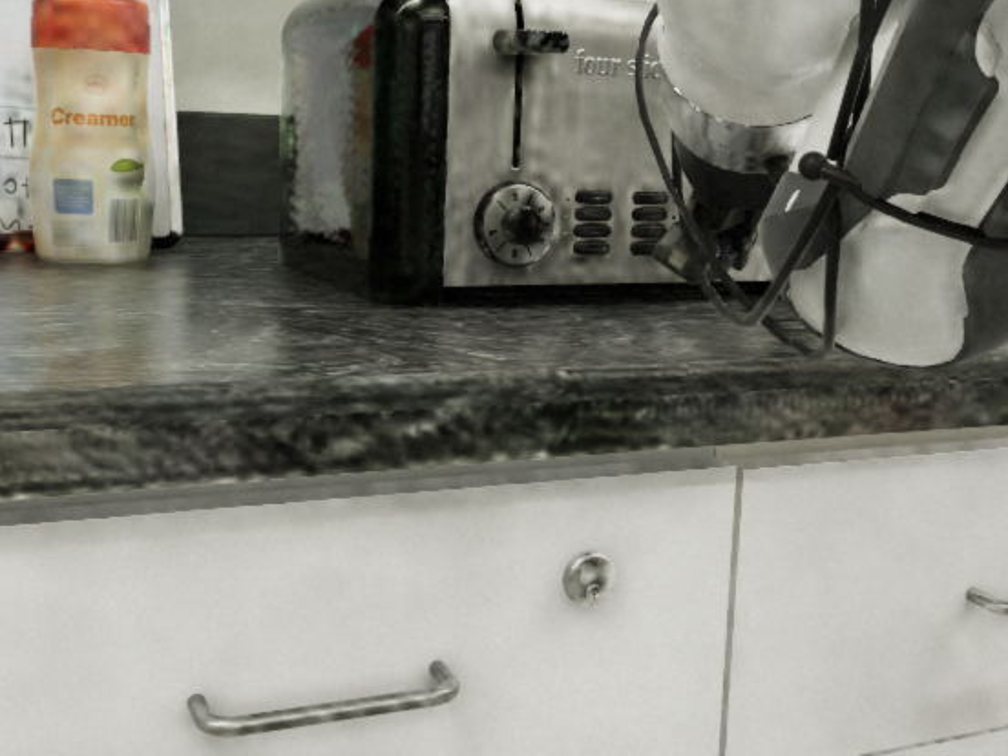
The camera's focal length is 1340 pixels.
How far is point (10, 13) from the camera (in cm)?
96.3
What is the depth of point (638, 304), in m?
0.802
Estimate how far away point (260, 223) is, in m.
1.109
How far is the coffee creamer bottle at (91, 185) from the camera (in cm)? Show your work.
Real size ≈ 13.7 cm
Edges: (91, 49), (91, 264)
Size in pixels = 264 − 49 = 215 px
Distance = focal length × real size / size in pixels = 1340 × 13.7 / 215 = 85.4 cm
